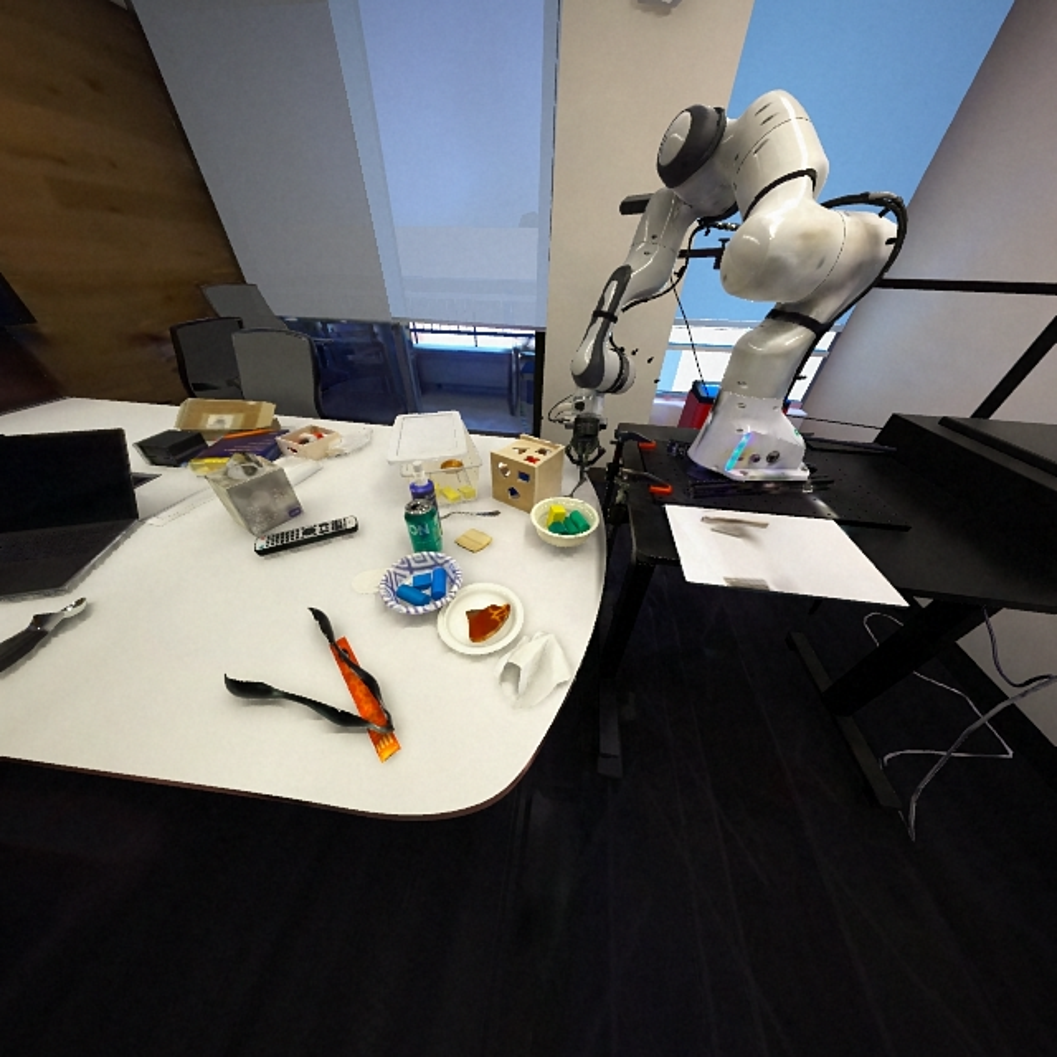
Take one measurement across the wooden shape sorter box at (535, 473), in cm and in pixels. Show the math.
Real size ≈ 19.2 cm
Edge pixels: (490, 473), (563, 473)
Size in the image = 563 − 490 = 73 px
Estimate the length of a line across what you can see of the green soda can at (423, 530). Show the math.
Real size ≈ 11.1 cm
Edge pixels: (417, 499), (427, 551)
Size in the image = √((427 − 417)² + (551 − 499)²) = 53 px
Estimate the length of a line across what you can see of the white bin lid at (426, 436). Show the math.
Real size ≈ 20.0 cm
Edge pixels: (390, 440), (463, 434)
Size in the image = √((463 − 390)² + (440 − 434)²) = 73 px
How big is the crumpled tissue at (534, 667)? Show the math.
Real size ≈ 10.9 cm
Edge pixels: (500, 684), (563, 653)
Size in the image = √((563 − 500)² + (684 − 653)²) = 70 px
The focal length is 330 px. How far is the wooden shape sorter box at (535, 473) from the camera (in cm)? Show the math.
Depth = focal length × real size / size in the image = 330 × 19.2 / 73 = 86.8 cm
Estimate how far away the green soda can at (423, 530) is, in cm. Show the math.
Depth = focal length × real size / size in the image = 330 × 11.1 / 53 = 69.1 cm
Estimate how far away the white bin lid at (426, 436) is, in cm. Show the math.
Depth = focal length × real size / size in the image = 330 × 20.0 / 73 = 90.4 cm
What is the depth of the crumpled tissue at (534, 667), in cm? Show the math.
Depth = focal length × real size / size in the image = 330 × 10.9 / 70 = 51.4 cm
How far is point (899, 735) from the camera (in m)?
1.158
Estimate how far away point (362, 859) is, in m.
0.895
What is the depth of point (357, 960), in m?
0.766
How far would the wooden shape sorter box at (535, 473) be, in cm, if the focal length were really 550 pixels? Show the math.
Depth = focal length × real size / size in the image = 550 × 19.2 / 73 = 144.7 cm
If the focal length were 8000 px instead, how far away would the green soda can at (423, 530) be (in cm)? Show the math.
Depth = focal length × real size / size in the image = 8000 × 11.1 / 53 = 1675.5 cm
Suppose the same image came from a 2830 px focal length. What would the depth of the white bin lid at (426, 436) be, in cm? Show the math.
Depth = focal length × real size / size in the image = 2830 × 20.0 / 73 = 775.3 cm
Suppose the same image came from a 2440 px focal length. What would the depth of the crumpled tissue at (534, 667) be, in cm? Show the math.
Depth = focal length × real size / size in the image = 2440 × 10.9 / 70 = 379.9 cm
